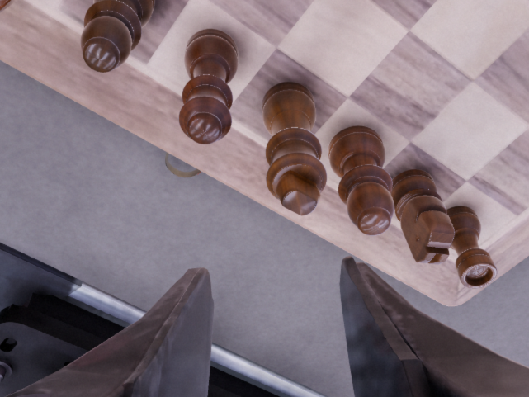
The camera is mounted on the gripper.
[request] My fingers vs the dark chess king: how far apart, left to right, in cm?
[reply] Right by 0.7 cm.
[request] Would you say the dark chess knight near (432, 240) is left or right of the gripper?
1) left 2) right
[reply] 2)
